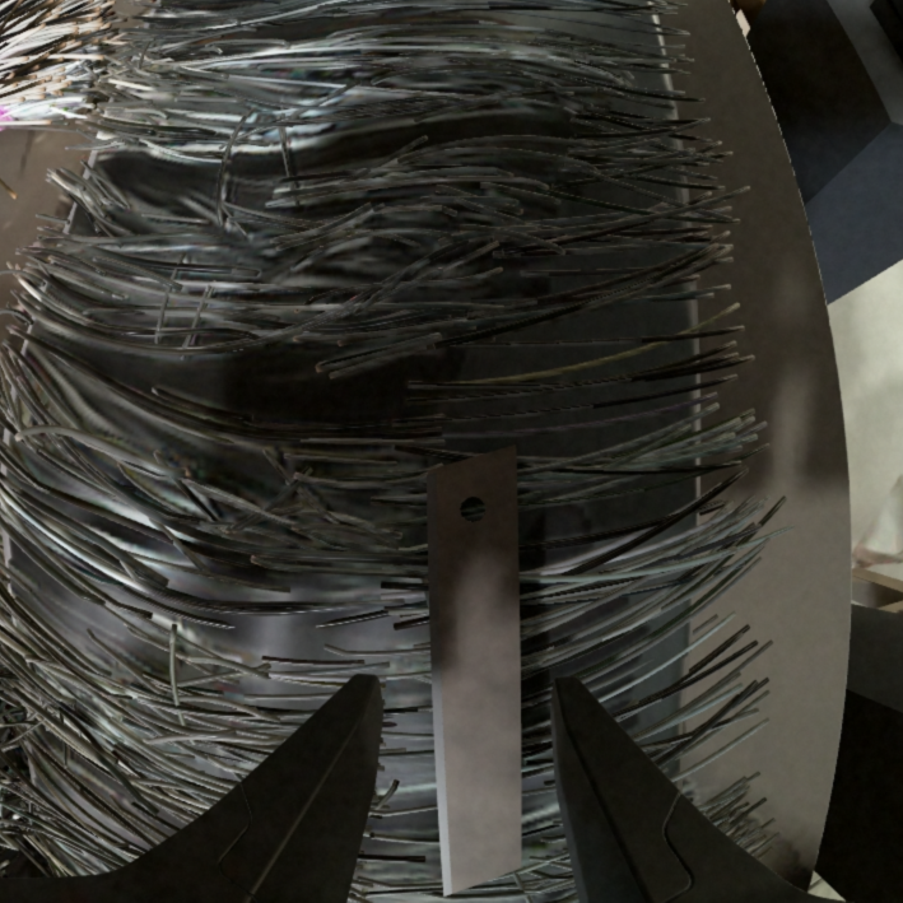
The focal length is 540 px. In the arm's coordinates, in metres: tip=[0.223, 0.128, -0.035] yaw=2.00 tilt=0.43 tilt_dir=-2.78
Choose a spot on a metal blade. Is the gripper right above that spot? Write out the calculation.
Metal blade: pixel (480, 559)
Where the gripper would land: (466, 676)
Gap right in the picture ≈ 0.002 m
Gap up in the picture ≈ 0.024 m
Picture right, in the arm's axes = (cos(yaw), sin(yaw)) = (cos(2.00), sin(2.00)) = (-0.416, 0.909)
Picture up, in the arm's axes = (-sin(yaw), cos(yaw)) = (-0.909, -0.416)
Move = gap right · picture right + gap up · picture up = 0.002 · (-0.416, 0.909) + 0.024 · (-0.909, -0.416) = (-0.023, -0.008) m
New position = tip + move = (0.223, 0.128) + (-0.023, -0.008) = (0.200, 0.120) m
Distance to move = √((-0.023)² + (-0.008)²) = 0.024 m
Lined up (within 0.02 m)? 0.024 ≥ 0.02, so no
